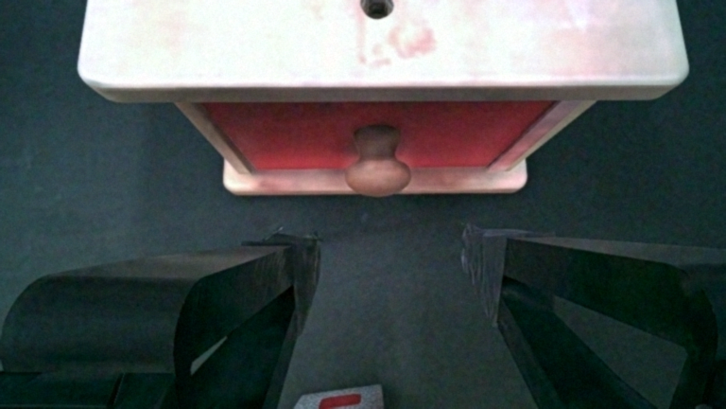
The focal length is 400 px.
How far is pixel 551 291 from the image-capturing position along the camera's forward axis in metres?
0.076

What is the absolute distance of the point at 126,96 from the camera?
0.099 metres

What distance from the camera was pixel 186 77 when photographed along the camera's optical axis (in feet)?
0.311

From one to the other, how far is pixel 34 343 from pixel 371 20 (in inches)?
3.56

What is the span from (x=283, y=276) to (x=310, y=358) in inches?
4.53

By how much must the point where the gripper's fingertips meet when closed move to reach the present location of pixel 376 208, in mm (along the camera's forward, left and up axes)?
(76, 1, 10)

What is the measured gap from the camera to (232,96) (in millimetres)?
99

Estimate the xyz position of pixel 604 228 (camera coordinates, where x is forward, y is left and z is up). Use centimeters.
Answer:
(20.0, -12.2, -1.2)

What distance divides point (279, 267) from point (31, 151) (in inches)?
7.96

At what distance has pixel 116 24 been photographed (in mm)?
98

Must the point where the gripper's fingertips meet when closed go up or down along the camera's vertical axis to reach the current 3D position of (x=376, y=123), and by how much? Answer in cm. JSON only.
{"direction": "up", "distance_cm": 4.1}

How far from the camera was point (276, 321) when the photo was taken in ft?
0.306

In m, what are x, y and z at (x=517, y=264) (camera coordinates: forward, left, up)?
(0.089, -0.035, -0.013)

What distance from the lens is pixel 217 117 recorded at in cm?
13.4

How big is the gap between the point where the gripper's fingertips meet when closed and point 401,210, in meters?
0.077

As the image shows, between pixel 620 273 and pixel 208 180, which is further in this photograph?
pixel 208 180

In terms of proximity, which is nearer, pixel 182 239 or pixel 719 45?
pixel 182 239

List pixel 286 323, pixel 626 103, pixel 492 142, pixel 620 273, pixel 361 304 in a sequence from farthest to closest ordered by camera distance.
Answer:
pixel 626 103, pixel 361 304, pixel 492 142, pixel 286 323, pixel 620 273

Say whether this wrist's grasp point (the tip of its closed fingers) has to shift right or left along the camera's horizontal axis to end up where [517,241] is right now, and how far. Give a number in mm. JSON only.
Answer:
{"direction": "right", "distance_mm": 26}

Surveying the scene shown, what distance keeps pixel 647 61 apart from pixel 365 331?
5.86 inches

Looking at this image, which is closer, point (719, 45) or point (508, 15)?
point (508, 15)

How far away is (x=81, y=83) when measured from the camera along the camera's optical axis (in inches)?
8.44

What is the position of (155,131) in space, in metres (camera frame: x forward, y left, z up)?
(0.209, 0.109, 0.039)

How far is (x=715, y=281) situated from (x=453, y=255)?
152mm

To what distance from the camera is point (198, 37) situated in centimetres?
9.7

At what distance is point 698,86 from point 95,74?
0.910ft

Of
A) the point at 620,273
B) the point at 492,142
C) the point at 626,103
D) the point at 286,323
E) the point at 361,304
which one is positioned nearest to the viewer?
the point at 620,273
